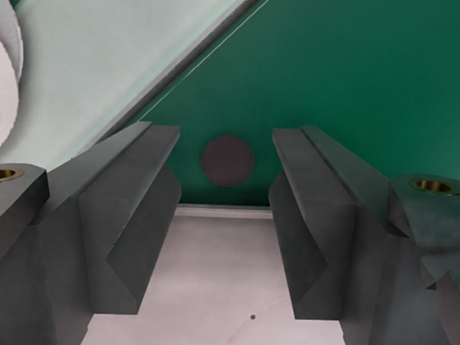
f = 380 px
Estimate the camera's range to the dark round sticker @ (238, 160).
(A) 0.238 meters (B) 0.842 meters (C) 0.126 meters (D) 0.448 meters
-> (C) 0.126 meters
the dark round sticker @ (238, 160), width
I need it in m.
-> 0.018 meters.
